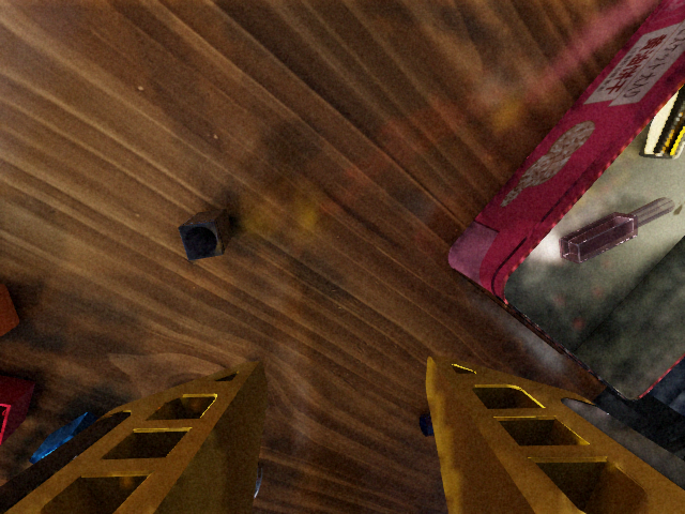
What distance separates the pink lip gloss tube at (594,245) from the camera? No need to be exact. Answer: Looks like 9 in.
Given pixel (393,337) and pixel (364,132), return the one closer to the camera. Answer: That would be pixel (364,132).
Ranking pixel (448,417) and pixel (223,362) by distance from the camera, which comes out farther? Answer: Pixel (223,362) is farther.
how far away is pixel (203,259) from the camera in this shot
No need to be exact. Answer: Maybe 7 in.
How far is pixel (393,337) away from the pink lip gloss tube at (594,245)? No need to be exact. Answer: I'd say 7 in.
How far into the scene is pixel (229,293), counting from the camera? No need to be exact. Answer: I'd say 8 in.
